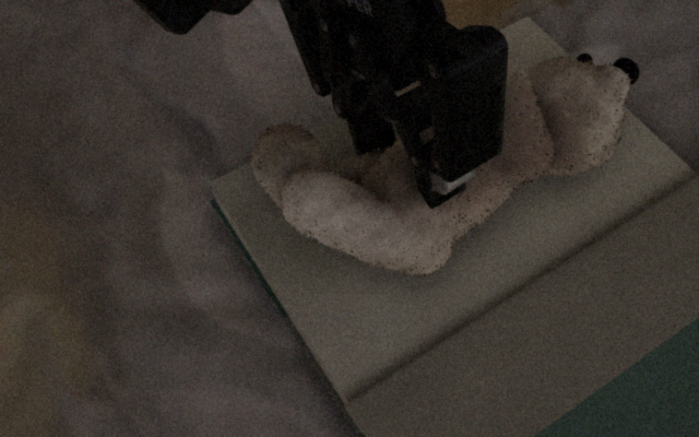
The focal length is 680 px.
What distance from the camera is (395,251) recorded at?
306 millimetres

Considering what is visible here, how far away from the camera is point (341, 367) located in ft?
1.077

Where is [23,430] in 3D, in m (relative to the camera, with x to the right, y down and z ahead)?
(-0.166, 0.108, 0.344)

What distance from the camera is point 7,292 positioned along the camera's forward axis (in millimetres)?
358

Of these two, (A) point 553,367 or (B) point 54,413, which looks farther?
(B) point 54,413

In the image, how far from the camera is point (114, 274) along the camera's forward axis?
15.45 inches

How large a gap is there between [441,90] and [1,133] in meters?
0.321

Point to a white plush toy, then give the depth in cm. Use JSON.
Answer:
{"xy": [362, 221], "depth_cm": 30.0}

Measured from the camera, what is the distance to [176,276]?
39.2 cm

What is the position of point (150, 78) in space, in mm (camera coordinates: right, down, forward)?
(-140, -98, 473)

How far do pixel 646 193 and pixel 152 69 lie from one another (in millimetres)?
333

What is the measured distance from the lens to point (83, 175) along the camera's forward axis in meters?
0.426

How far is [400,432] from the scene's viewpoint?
30.0 cm

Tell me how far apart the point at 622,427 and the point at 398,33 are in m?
0.187

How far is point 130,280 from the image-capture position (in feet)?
1.281

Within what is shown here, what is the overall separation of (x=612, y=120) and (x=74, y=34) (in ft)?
1.224

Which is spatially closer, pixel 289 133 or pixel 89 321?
pixel 289 133

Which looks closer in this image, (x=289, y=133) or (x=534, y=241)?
(x=289, y=133)
